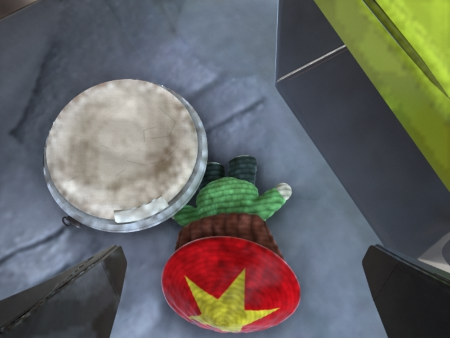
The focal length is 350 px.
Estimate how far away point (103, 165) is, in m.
0.200
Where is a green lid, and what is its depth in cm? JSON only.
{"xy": [383, 57], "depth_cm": 12.0}
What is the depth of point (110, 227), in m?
0.203
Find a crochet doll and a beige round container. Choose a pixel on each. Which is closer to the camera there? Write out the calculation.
Crochet doll: pixel (234, 267), depth ~ 16.9 cm
Beige round container: pixel (101, 137), depth ~ 20.6 cm
Depths: 16.9 < 20.6
Closer: crochet doll
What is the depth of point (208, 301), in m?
0.172
